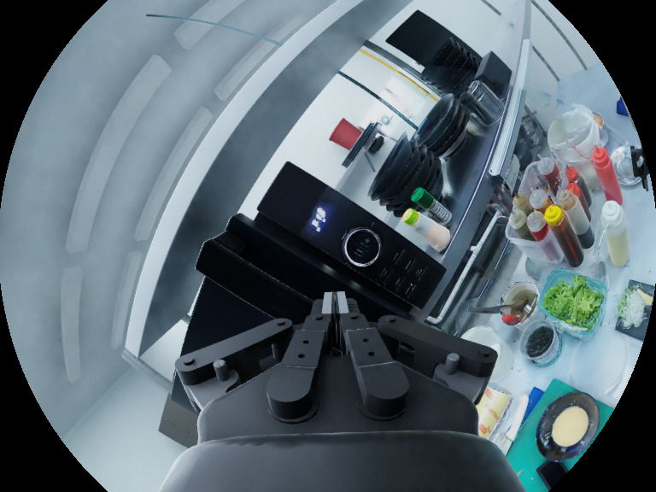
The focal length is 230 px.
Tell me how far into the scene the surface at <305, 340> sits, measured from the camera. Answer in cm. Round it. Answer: 8 centimeters.
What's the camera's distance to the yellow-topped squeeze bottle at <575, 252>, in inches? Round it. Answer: 15 inches.
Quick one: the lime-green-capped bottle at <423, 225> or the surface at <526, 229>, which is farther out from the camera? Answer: The surface at <526, 229>.
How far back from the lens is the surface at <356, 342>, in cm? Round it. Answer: 8 centimeters.
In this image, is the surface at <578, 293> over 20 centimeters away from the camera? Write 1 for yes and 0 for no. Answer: 1
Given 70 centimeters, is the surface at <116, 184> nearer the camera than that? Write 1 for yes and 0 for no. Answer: 0
